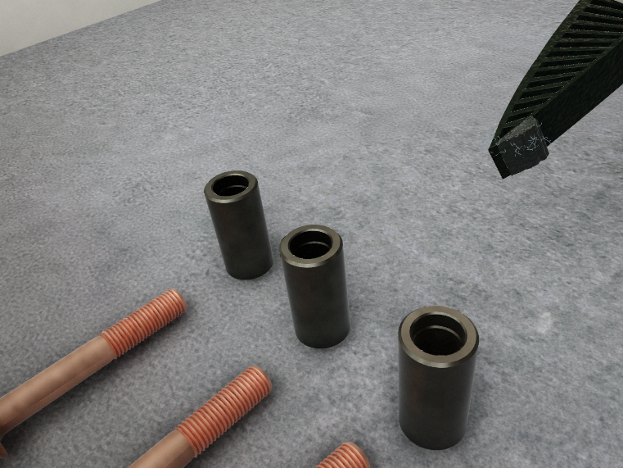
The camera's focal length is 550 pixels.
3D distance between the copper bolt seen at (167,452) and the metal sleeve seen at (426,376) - 2.6 inches
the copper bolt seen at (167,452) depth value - 5.3 inches
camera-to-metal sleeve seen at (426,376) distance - 4.8 inches
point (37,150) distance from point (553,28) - 12.4 inches
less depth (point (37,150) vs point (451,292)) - point (451,292)
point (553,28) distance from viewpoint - 13.5 inches
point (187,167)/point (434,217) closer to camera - point (434,217)
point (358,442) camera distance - 5.7 inches
